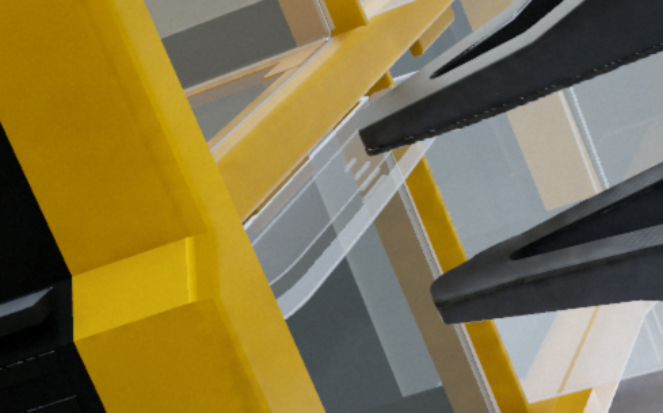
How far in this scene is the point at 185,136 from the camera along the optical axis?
0.339 m

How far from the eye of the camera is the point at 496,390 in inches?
18.90

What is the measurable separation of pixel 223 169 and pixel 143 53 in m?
0.043

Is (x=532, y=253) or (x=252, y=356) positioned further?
(x=532, y=253)

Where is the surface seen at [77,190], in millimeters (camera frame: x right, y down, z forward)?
(-39, -3, 339)

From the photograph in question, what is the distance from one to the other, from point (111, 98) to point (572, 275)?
3.26 inches

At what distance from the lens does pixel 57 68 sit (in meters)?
0.333

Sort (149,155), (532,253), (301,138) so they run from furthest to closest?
1. (301,138)
2. (532,253)
3. (149,155)

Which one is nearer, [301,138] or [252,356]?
[252,356]

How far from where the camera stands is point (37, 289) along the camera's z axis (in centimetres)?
34.7

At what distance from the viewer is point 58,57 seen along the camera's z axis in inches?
13.08

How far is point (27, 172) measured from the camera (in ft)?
1.116

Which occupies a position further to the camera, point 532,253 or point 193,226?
point 532,253

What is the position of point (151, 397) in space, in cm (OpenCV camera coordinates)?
(-2.8, 3.0, 33.7)

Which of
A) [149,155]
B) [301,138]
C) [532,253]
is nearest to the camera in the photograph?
[149,155]

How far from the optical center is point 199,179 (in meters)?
0.339

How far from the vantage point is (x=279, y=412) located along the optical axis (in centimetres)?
33.9

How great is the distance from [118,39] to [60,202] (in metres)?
0.028

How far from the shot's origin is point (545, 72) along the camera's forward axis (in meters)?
0.347

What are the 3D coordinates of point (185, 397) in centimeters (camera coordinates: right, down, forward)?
(-2.3, 2.9, 33.6)

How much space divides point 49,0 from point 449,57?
76 mm
